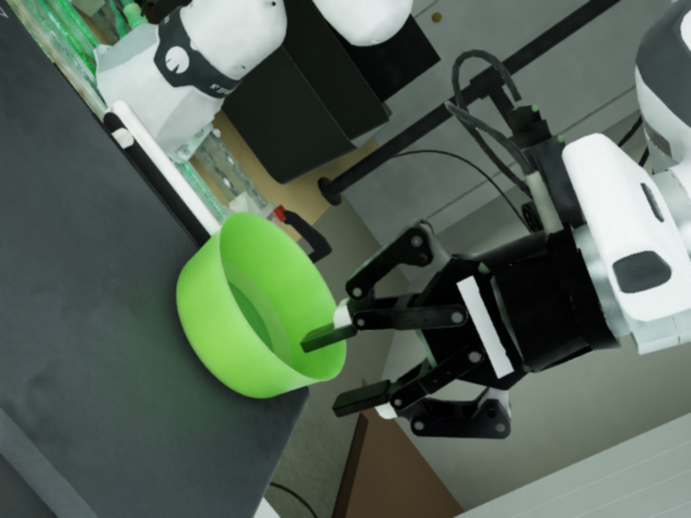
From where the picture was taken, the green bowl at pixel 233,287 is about 19 in away.
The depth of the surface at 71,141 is 16 in.
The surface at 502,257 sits 15 in from the camera.
